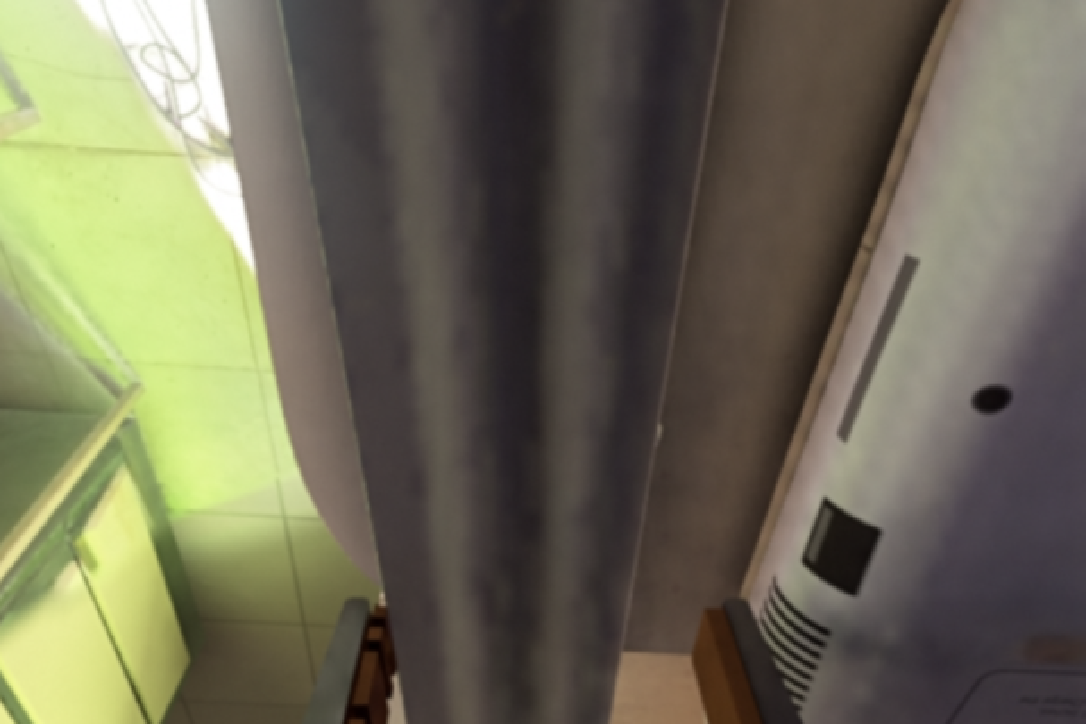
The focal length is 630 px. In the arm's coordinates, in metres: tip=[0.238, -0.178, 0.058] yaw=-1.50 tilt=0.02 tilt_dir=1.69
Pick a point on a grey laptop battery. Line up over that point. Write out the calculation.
Grey laptop battery: pixel (534, 263)
Where the gripper would land: (543, 569)
Error right in the picture ≈ -0.004 m
Error up in the picture ≈ 0.059 m
Picture right, in the arm's axes = (cos(yaw), sin(yaw)) = (cos(-1.50), sin(-1.50)) = (0.071, -0.997)
Picture up, in the arm's axes = (-sin(yaw), cos(yaw)) = (0.997, 0.071)
Move = error right · picture right + error up · picture up = -0.004 · (0.071, -0.997) + 0.059 · (0.997, 0.071) = (0.059, 0.008) m
Goal = tip + move = (0.238, -0.178) + (0.059, 0.008) = (0.297, -0.170) m
Distance to move = √(0.059² + 0.008²) = 0.060 m
Already lined up (within 0.02 m)? 0.060 ≥ 0.02, so no
